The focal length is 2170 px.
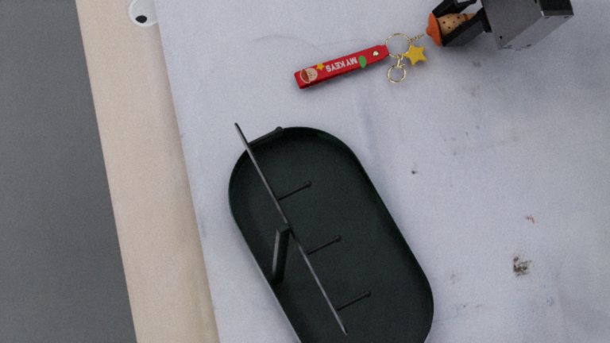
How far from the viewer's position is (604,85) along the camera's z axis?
2418mm

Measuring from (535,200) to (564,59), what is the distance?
167mm

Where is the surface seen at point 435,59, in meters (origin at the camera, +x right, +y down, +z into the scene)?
(0.146, -0.125, 2.430)

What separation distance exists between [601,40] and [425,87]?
0.675 ft

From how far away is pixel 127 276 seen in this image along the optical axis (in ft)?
7.825

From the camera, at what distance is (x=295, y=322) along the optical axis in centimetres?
234.4

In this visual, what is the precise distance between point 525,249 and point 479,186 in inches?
3.43

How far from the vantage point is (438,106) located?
241.4 cm

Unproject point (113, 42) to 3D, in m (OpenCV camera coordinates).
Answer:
(-0.218, -0.146, 2.465)

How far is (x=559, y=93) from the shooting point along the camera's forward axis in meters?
2.416

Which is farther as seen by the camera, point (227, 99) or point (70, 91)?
point (70, 91)

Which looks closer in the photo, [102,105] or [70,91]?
[102,105]

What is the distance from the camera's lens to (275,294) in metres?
2.324

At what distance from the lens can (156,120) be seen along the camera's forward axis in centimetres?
243.7

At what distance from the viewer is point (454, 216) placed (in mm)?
2377

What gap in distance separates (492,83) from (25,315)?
881 millimetres
